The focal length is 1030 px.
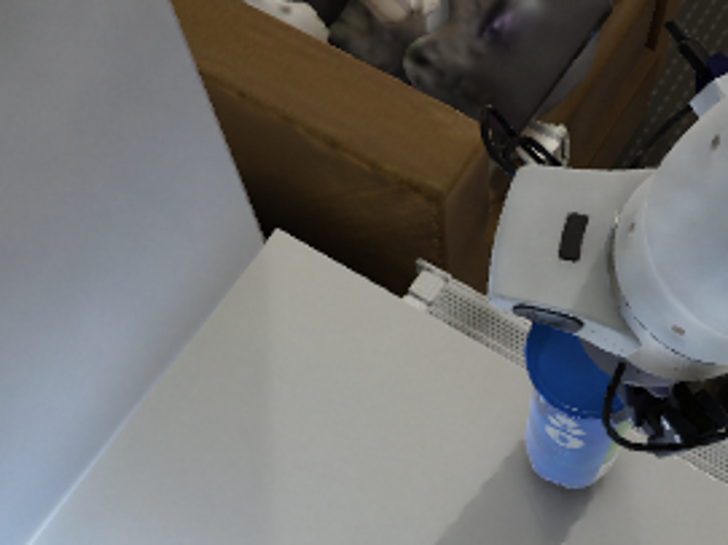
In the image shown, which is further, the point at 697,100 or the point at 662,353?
the point at 697,100

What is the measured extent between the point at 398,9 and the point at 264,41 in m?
0.199

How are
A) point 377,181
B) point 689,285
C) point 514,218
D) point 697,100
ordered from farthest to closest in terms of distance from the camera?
point 377,181
point 697,100
point 514,218
point 689,285

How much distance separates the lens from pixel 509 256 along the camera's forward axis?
434 mm

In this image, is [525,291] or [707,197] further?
[525,291]

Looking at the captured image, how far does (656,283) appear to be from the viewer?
37.8 cm

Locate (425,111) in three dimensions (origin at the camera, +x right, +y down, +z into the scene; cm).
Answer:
(6.5, -16.8, 108.3)

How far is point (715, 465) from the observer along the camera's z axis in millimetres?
974

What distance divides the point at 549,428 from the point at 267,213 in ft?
2.466

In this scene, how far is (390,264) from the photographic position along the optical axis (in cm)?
125.8

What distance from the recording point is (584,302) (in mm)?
421

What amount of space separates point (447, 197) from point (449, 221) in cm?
5.4

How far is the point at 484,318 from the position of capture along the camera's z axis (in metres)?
1.066

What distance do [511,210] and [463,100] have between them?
876 millimetres

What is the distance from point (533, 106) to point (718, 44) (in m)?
0.794

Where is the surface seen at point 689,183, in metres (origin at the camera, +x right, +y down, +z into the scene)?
(0.105, -0.029, 0.327)

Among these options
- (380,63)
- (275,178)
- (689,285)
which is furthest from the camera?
(380,63)

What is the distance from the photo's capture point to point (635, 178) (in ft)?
1.415

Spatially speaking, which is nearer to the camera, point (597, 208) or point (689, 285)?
point (689, 285)

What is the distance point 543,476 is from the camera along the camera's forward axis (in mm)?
795

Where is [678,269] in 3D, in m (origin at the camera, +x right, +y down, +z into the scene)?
(0.108, -0.001, 0.347)

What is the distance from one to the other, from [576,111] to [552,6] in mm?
140

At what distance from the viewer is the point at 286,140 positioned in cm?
114.2
